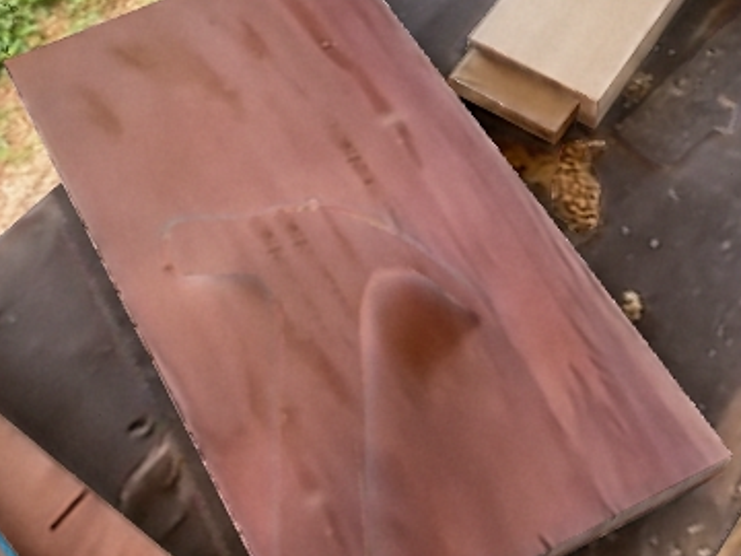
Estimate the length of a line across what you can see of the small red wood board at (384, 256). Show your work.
Physical size ≈ 18.9 cm
Edges: (158, 372), (524, 185)
Apparent size = √((524 - 158)² + (372 - 185)²) = 411 px
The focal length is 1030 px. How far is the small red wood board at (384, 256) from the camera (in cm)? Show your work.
Distance from the camera = focal length · physical size / apparent size = 1030 · 18.9 / 411 = 47.4 cm
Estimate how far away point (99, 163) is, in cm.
48.6
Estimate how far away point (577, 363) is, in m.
0.440
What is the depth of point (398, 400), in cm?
42.9
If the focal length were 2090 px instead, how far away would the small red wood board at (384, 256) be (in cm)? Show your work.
Distance from the camera = focal length · physical size / apparent size = 2090 · 18.9 / 411 = 96.1 cm
